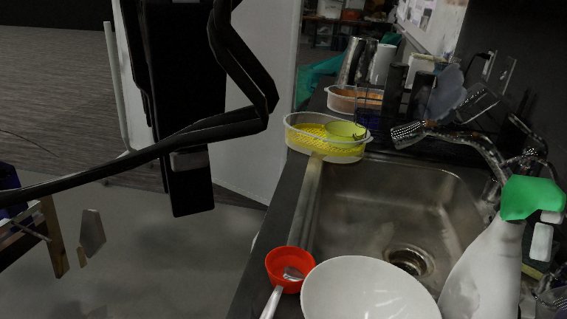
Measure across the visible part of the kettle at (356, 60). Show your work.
True span: about 13.2 cm
Edges: (343, 58), (374, 64)
Span in the image = sqrt((374 - 343)^2 + (64 - 58)^2) = 32 px
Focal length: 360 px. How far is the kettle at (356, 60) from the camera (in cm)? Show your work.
Depth = focal length * true span / span in the image = 360 * 13.2 / 32 = 148.5 cm
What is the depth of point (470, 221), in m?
0.840
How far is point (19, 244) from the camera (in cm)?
38.8
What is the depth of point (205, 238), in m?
1.971
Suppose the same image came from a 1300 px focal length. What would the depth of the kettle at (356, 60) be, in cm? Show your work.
Depth = focal length * true span / span in the image = 1300 * 13.2 / 32 = 536.2 cm
